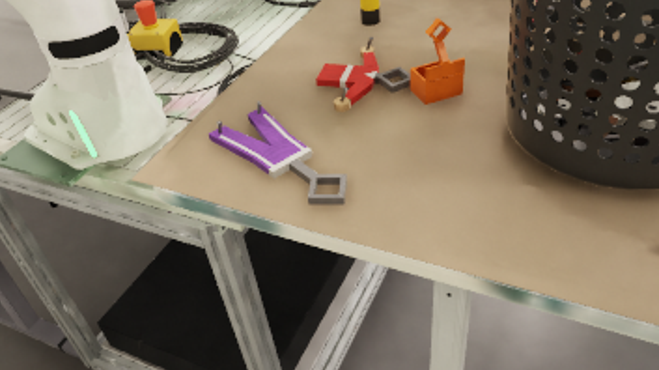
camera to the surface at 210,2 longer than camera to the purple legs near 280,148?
yes
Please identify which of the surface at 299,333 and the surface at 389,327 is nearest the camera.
the surface at 299,333
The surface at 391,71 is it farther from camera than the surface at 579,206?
yes
